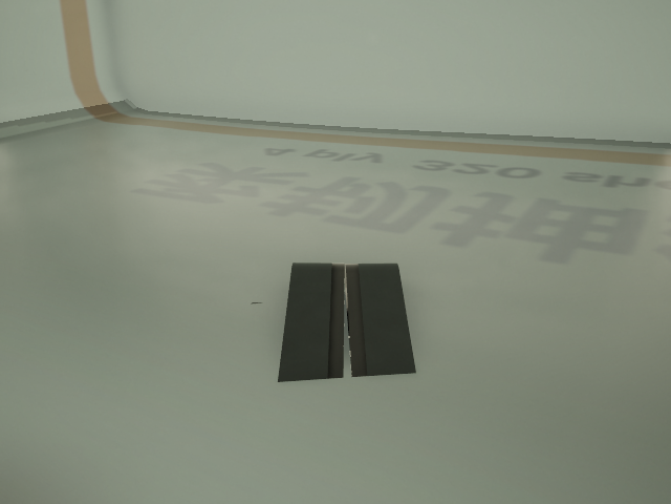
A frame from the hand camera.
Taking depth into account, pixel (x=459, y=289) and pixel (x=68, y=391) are 1.9 inches apart.
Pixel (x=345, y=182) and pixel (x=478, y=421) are 3.2 inches apart.
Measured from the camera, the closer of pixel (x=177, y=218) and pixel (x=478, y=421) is pixel (x=478, y=421).
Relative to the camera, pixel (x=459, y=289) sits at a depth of 3.4 inches.
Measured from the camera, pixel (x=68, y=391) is 2.6 inches away.
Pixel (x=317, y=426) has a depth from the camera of 2.4 inches.
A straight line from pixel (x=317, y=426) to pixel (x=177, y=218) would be 2.5 inches long.
